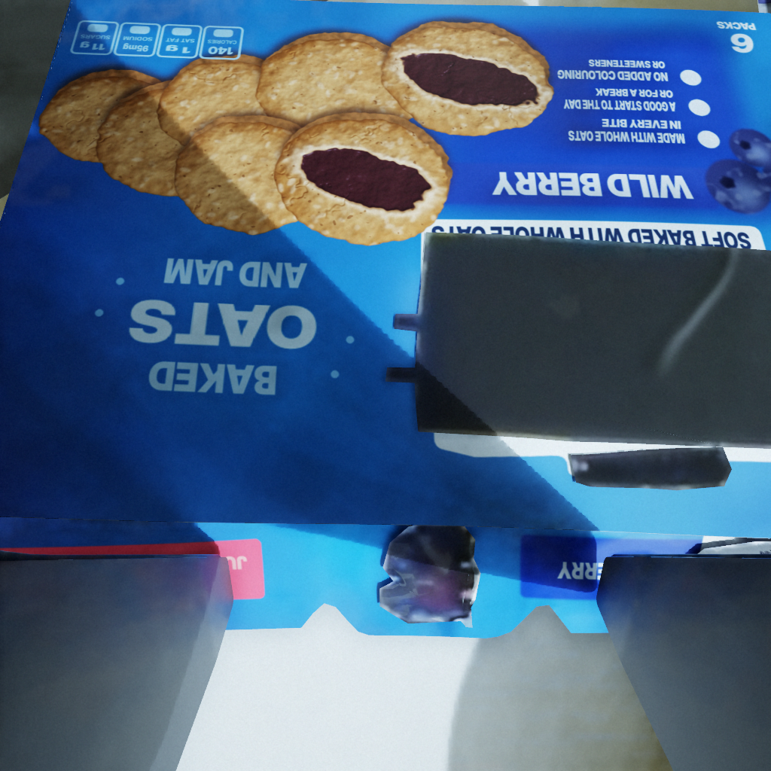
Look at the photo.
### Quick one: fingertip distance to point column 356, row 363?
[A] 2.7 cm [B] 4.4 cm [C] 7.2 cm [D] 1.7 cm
B

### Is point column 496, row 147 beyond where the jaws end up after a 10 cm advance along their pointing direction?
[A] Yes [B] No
B

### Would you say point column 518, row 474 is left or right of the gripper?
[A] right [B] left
A

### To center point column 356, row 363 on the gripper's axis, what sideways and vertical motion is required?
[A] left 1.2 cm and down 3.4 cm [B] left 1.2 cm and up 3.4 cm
B

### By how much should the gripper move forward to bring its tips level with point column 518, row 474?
0.8 cm

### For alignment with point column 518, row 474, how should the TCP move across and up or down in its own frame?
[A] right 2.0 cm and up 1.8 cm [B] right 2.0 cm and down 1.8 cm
A

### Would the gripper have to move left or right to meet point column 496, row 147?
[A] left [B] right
B

